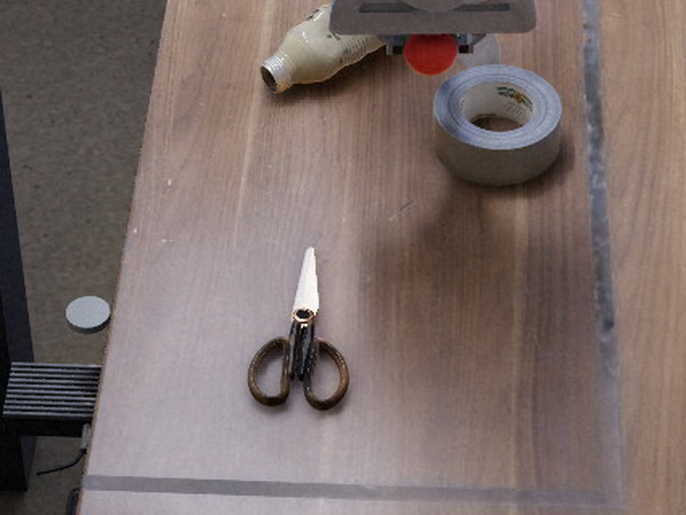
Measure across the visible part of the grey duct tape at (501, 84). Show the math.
True size ≈ 14.2 cm
Edge pixels: (445, 80), (547, 167)
Apparent size = √((547 - 445)² + (167 - 80)²) = 134 px
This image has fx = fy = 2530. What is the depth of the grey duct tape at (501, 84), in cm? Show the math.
Depth = focal length × true size / apparent size = 2530 × 14.2 / 134 = 268.1 cm
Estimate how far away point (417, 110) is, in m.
2.676
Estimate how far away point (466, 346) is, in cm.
243.2
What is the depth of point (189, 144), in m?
2.632
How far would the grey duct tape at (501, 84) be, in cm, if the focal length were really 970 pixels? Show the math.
Depth = focal length × true size / apparent size = 970 × 14.2 / 134 = 102.8 cm
